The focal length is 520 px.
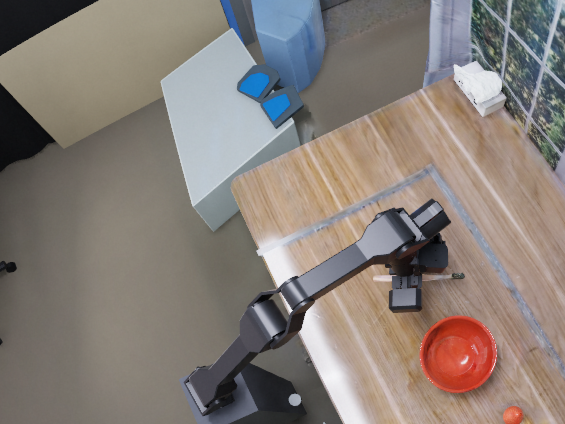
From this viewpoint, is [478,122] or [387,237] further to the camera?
[478,122]

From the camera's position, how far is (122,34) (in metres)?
2.124

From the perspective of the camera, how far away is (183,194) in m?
2.338

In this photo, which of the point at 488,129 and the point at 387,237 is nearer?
the point at 387,237

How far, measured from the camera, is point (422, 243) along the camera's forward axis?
2.773ft

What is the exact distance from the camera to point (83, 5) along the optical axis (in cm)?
194.9

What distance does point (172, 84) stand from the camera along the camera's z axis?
2.237 meters

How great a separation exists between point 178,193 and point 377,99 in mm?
1012

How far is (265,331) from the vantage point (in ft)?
2.718

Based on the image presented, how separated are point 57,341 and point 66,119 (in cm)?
106.0

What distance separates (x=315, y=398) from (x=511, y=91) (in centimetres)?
130.7

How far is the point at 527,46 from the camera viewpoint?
1.012 m

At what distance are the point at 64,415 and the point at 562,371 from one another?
192.2 cm

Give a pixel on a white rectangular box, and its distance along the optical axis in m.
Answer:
(223, 103), 2.148 m

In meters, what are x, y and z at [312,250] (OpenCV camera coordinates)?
(0.069, 0.090, 1.217)

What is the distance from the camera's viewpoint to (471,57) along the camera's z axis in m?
1.356

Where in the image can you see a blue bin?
(291,55)

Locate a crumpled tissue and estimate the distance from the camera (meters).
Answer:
[482,85], 1.223 meters

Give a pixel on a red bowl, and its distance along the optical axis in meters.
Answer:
(446,344), 1.074 meters

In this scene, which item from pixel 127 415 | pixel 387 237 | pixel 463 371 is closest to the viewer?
pixel 387 237

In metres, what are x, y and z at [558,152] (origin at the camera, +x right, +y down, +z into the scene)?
(0.655, -0.130, 1.120)
